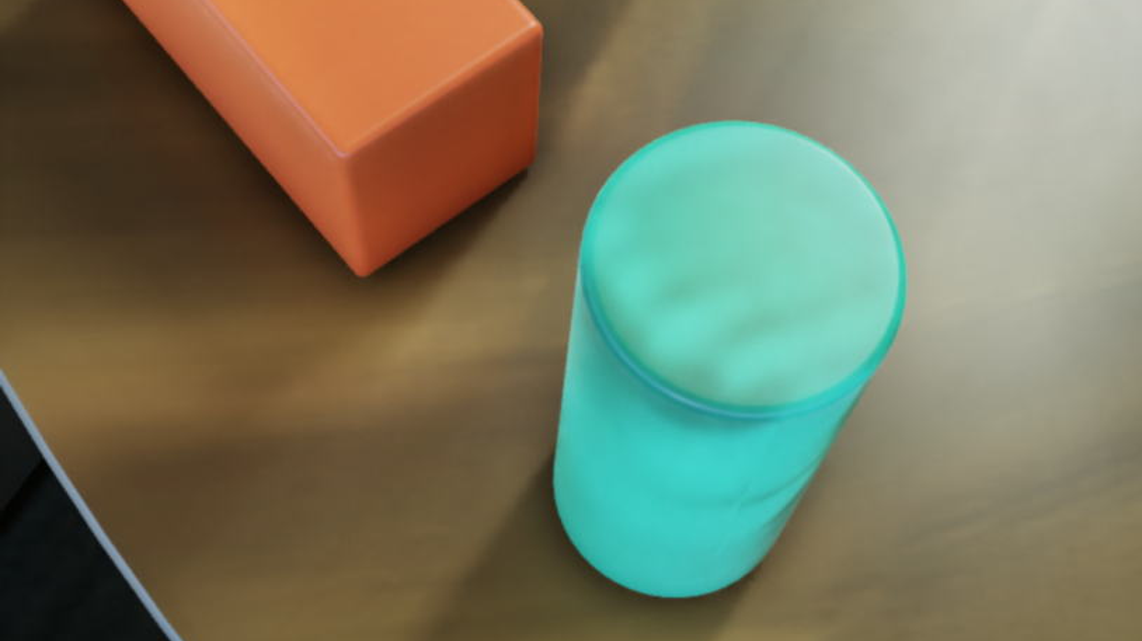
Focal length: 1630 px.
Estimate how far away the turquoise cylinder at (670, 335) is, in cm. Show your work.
Real size ≈ 2.8 cm
Edge pixels: (576, 279), (838, 434)
Size in pixels = √((838 − 576)² + (434 − 279)²) = 304 px
Depth = focal length × real size / size in pixels = 1630 × 2.8 / 304 = 15.0 cm
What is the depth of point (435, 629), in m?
0.188
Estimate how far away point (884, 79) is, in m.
0.224
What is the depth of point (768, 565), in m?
0.196
